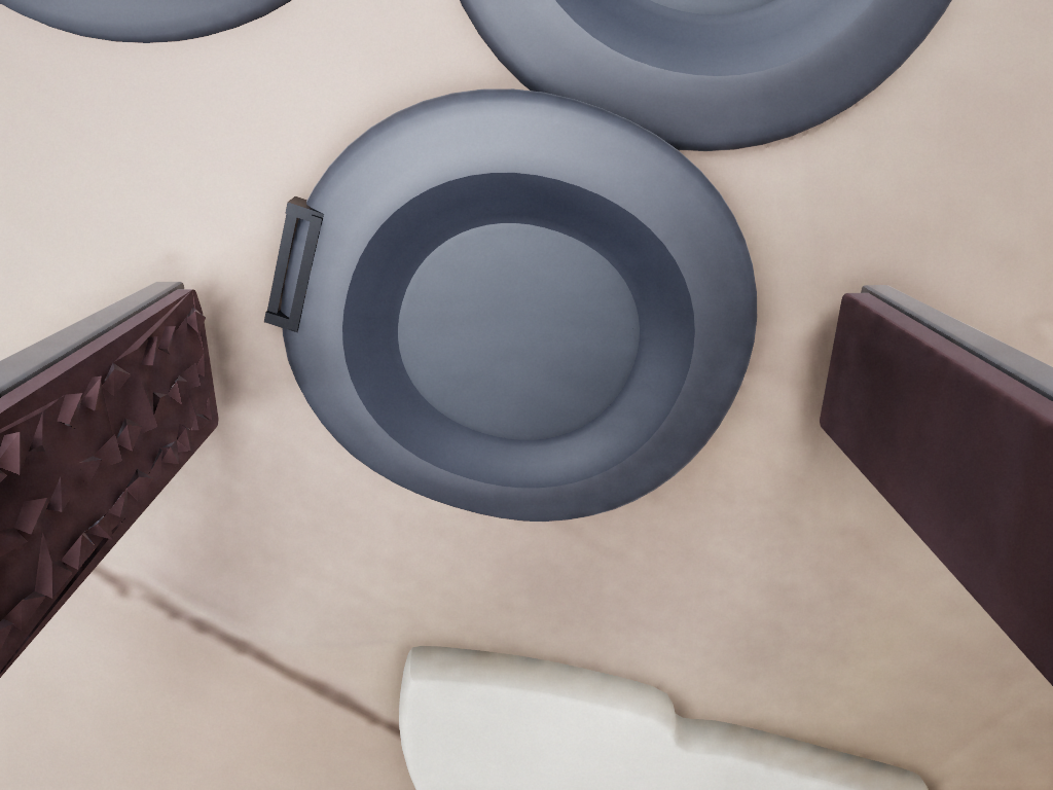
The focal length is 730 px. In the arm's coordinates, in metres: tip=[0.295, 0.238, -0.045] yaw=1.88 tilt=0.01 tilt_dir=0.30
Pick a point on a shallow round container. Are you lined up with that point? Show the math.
Shallow round container: at (485, 332)
Where the gripper would land: (524, 344)
Error right in the picture ~ -0.005 m
Error up in the picture ~ 0.002 m
Picture right, in the arm's axes = (cos(yaw), sin(yaw)) = (cos(1.88), sin(1.88)) = (-0.304, 0.953)
Picture up, in the arm's axes = (-sin(yaw), cos(yaw)) = (-0.953, -0.304)
Move = error right * picture right + error up * picture up = -0.005 * (-0.304, 0.953) + 0.002 * (-0.953, -0.304) = (0.000, -0.005) m
New position = tip + move = (0.295, 0.238) + (0.000, -0.005) = (0.295, 0.233) m
Length of the move = sqrt(0.000**2 + (-0.005)**2) = 0.005 m
Lined up (within 0.02 m)? 0.005 < 0.02, so yes
